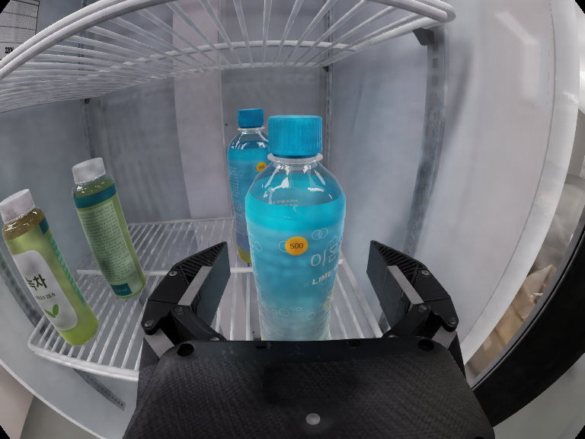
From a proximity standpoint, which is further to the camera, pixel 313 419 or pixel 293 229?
pixel 293 229

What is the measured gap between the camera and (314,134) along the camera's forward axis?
4.93 inches

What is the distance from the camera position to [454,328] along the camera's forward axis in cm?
7.9

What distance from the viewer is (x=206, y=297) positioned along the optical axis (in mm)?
115

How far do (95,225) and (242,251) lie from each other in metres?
0.194

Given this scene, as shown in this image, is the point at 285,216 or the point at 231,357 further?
the point at 285,216

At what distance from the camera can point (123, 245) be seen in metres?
0.243

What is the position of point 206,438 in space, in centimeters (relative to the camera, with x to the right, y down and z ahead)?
(-1.7, 4.4, 3.3)

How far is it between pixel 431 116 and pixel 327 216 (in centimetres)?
10.6

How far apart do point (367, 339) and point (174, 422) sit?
5.5 cm

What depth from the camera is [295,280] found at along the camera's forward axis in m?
0.144

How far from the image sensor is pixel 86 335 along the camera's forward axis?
0.188 meters

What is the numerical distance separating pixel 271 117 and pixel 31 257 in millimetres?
244

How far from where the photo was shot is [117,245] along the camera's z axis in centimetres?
23.5

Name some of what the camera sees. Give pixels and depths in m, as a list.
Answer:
- white capped green bottle (71, 318): 0.171 m

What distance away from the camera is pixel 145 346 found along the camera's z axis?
0.075 metres

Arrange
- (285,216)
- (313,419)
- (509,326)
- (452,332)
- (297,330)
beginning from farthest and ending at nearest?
1. (509,326)
2. (297,330)
3. (285,216)
4. (452,332)
5. (313,419)

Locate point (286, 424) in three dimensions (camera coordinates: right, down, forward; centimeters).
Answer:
(-0.1, 4.2, 3.8)
